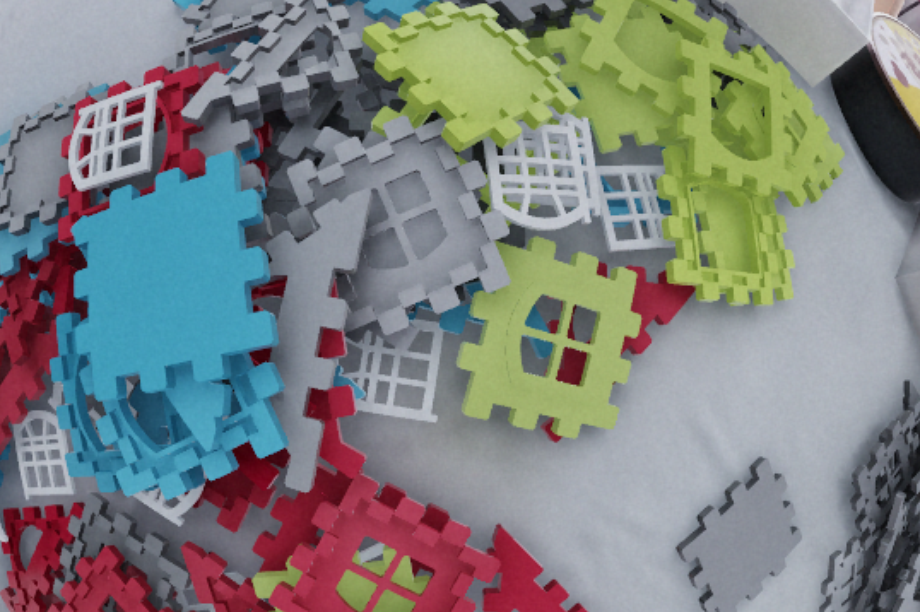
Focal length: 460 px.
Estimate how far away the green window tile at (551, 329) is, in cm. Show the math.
Physical size ≈ 4.8 cm
Endpoints: (527, 428), (568, 265)
Size in pixels = sqrt((568 - 527)^2 + (428 - 265)^2) = 168 px
Depth = focal length * physical size / size in pixels = 460 * 4.8 / 168 = 13.1 cm
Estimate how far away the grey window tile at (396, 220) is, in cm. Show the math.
Physical size ≈ 4.7 cm
Endpoints: (366, 151), (436, 312)
Size in pixels = sqrt((436 - 366)^2 + (312 - 151)^2) = 176 px
Depth = focal length * physical size / size in pixels = 460 * 4.7 / 176 = 12.3 cm
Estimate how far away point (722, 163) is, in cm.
12.0
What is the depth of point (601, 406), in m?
0.127
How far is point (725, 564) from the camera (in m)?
0.125
